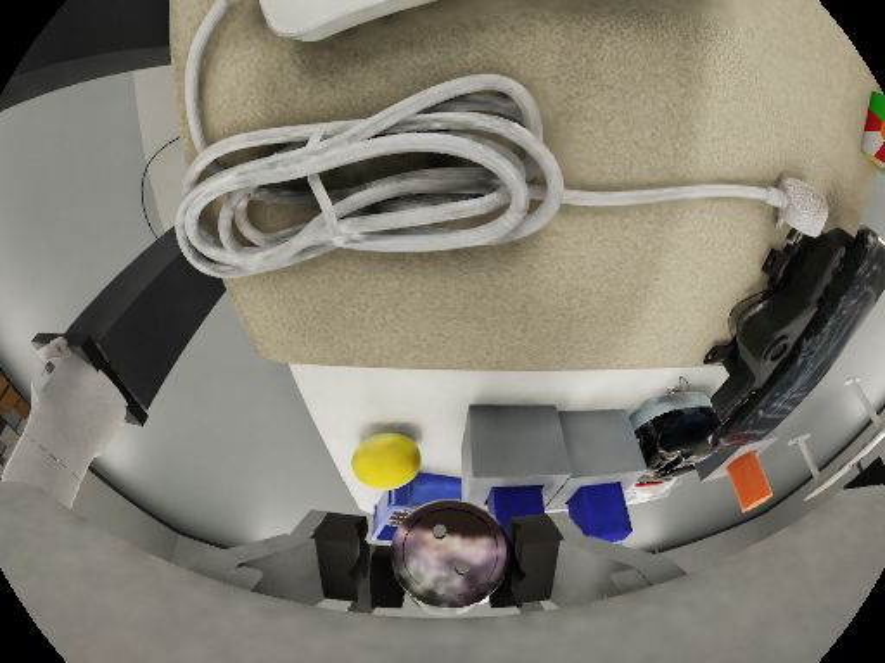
How far does the yellow lemon sit from the gripper fingertips?
a: 10.2 inches
b: 16.8 inches
c: 6.2 inches
d: 3.7 inches
a
In order to align with point (540, 475), should the arm translate left or right?
a: left
b: right
b
In this image, is the grey box at (526, 435) less than 20 inches from the tips of the fingers?
a: Yes
b: No
a
lateral delta fingertips to the white plug
a: 8.2 inches left
b: 8.2 inches right
b
Advance the TCP 2 inches along its approach direction: would it remain short of the white plug?
a: Yes
b: No
b
What vertical jog, in the gripper's frame, puts the fingertips in line with the white plug?
a: 5.2 inches down
b: 5.2 inches up
b
